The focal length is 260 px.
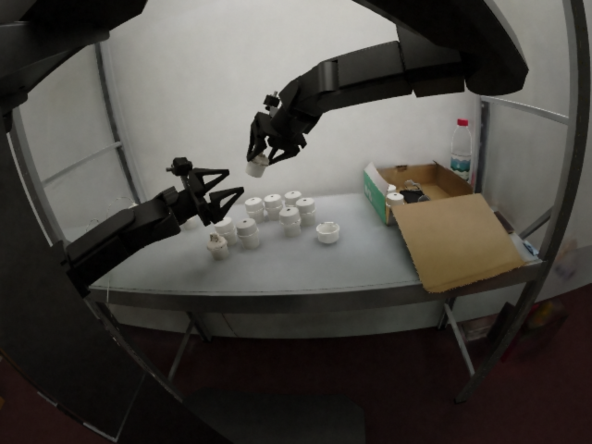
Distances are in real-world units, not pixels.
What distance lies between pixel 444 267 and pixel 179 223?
0.508 m

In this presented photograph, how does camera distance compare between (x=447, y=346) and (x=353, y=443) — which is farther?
(x=447, y=346)

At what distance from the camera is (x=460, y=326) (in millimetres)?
1053

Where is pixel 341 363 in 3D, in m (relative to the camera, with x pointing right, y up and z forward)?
(0.203, -0.625, 1.040)

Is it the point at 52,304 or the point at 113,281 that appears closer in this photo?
the point at 52,304

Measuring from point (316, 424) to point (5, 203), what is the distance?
0.836 m

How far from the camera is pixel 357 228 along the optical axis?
2.011 feet

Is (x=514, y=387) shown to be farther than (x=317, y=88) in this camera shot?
Yes

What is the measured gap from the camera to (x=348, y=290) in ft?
1.455

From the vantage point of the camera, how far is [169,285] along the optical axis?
519 mm

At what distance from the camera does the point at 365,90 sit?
0.337m

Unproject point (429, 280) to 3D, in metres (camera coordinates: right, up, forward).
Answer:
(0.236, -0.104, 0.416)

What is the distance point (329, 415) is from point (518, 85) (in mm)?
886

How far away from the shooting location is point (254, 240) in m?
0.595

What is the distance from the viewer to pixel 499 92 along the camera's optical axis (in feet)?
0.888

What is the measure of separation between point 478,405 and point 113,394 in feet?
3.917

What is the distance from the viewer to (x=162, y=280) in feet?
1.758
